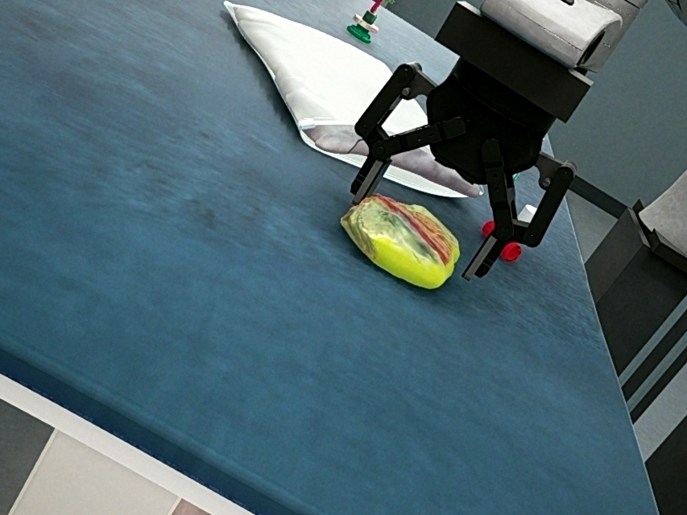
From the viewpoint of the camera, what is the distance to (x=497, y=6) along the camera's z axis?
0.520 metres

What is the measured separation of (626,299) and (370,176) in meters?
0.618

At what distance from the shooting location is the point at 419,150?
80.0cm

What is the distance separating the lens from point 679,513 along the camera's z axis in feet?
2.409

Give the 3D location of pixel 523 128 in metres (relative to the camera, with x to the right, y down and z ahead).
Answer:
(0.117, -0.084, 0.606)

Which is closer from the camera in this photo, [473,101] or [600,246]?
[473,101]

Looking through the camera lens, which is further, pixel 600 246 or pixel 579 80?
pixel 600 246

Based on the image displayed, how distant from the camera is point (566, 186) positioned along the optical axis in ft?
1.991

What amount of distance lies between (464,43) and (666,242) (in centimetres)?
67.3

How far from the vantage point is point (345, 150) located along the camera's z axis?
0.770 meters

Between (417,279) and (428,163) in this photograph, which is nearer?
(417,279)

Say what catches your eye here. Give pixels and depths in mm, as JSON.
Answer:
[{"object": "white plastic bag", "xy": [311, 76], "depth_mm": 822}]

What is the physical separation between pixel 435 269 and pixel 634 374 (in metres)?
0.668

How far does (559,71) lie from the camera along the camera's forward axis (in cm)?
52.7

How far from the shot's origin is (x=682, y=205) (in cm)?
114.0

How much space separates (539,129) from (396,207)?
0.363ft

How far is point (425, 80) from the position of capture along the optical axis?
62.6 cm

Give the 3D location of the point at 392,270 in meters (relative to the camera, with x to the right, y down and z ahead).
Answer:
(0.033, 0.009, 0.623)
